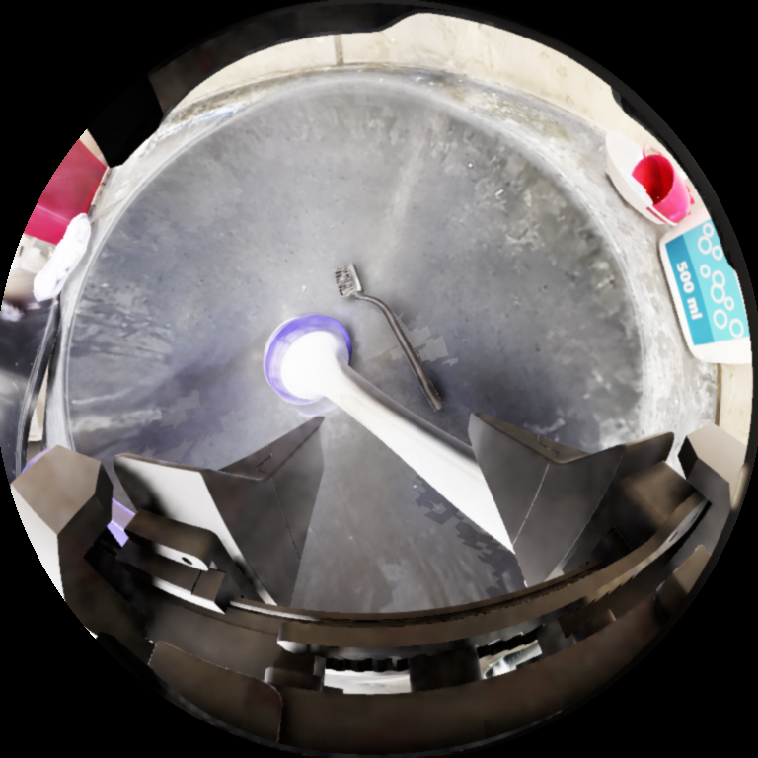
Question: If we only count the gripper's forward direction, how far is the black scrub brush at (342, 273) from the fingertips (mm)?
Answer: Looks like 173 millimeters.

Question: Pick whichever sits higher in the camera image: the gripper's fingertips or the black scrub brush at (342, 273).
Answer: In the camera image, the black scrub brush at (342, 273) appears higher than the gripper's fingertips.

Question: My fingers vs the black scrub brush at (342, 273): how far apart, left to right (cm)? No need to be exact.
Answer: Maybe 4 centimeters left.

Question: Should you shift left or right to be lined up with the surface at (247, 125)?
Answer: Left, that's it.

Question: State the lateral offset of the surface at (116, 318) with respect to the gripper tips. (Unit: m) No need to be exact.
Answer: Approximately 0.26 meters left.

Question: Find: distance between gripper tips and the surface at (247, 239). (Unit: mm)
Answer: 250 millimeters from the fingertips.

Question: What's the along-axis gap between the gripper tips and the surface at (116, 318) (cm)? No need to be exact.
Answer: That'd be 8 centimeters.

